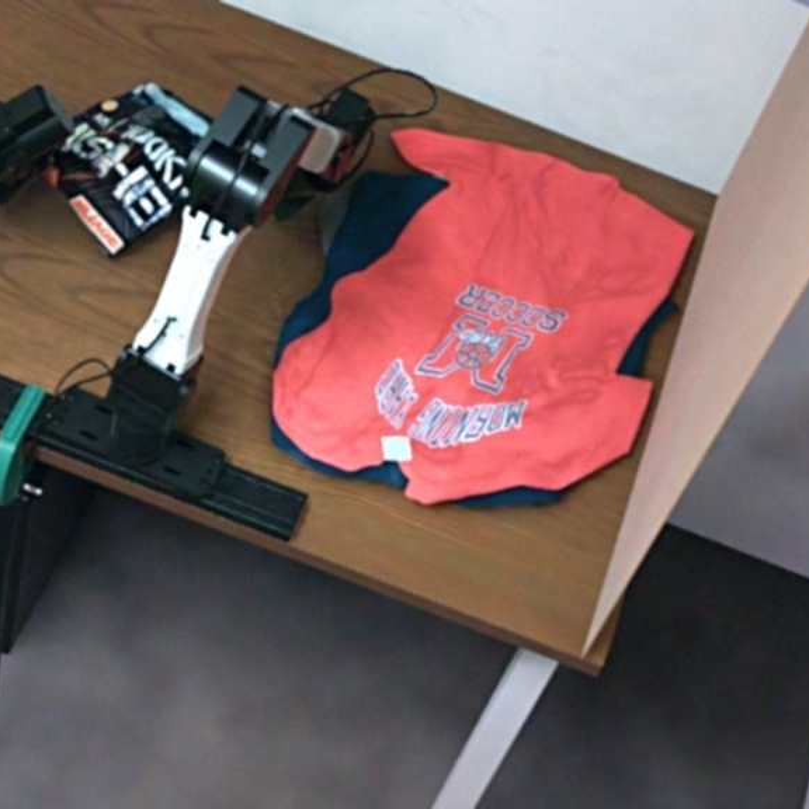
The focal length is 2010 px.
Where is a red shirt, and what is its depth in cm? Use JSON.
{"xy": [507, 371], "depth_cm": 248.4}
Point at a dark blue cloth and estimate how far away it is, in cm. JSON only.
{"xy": [367, 215], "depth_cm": 260.3}
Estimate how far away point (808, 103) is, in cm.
224.2
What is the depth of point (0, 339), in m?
2.378
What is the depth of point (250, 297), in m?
2.503
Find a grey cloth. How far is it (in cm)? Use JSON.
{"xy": [332, 214], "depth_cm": 260.6}
